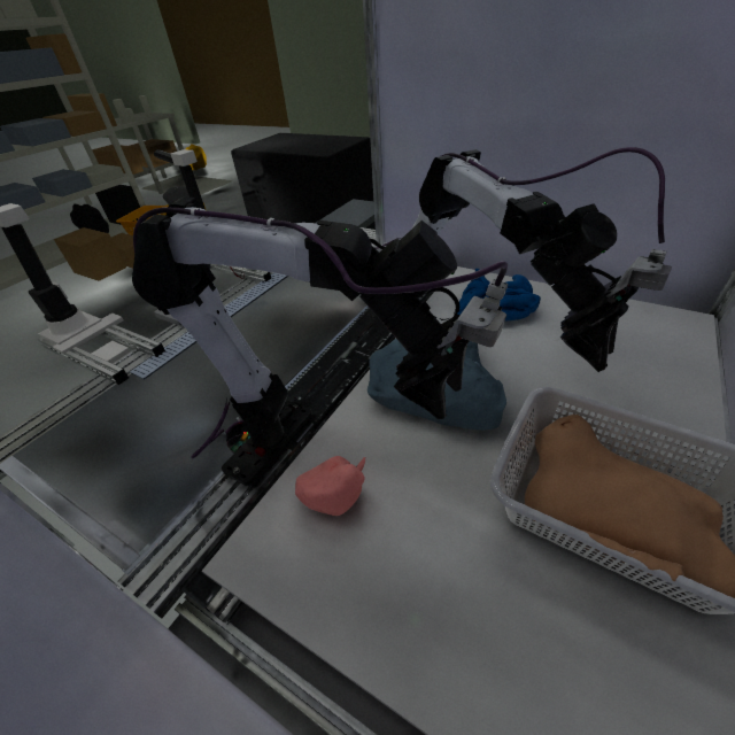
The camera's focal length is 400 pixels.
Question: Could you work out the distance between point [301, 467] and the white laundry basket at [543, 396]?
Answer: Roughly 466 millimeters.

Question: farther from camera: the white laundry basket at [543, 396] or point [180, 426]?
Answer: Point [180, 426].

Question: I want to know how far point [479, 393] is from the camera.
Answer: Roughly 741 millimeters.

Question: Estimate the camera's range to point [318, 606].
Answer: Roughly 569 millimeters.

